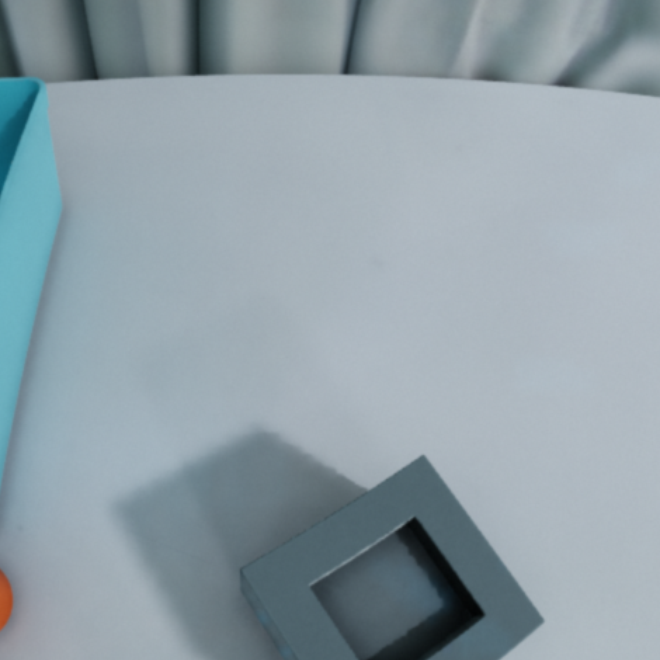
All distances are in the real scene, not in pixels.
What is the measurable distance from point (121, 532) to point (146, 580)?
0.029 meters

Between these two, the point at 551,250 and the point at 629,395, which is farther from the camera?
the point at 551,250

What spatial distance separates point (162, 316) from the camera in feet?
1.228

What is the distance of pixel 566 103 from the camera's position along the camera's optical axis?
524mm

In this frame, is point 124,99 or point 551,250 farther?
point 124,99

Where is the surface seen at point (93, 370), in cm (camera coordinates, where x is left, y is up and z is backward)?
(13.6, -2.5, -35.2)

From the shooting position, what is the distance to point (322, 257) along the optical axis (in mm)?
409

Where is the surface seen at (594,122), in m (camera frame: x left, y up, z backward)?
(-0.239, 0.176, -0.515)

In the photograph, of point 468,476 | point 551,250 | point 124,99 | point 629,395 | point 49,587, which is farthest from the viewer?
point 124,99

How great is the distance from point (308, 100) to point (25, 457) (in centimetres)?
33.7

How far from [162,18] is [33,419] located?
315 millimetres

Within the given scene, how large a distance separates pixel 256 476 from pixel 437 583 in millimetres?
120

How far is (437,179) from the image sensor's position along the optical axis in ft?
1.496

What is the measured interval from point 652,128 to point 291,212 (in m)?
0.359

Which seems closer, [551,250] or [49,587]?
[49,587]

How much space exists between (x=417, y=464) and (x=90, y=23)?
0.406 meters

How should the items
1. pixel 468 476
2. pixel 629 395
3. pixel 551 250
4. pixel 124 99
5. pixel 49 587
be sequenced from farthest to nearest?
pixel 124 99 > pixel 551 250 > pixel 629 395 > pixel 468 476 > pixel 49 587

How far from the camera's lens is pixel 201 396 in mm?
353

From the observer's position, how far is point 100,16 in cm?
42.9

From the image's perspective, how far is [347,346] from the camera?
0.380 meters

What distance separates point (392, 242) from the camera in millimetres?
422

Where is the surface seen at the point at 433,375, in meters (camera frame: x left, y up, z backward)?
(-0.061, -0.027, -0.377)

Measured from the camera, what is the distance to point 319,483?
337 mm
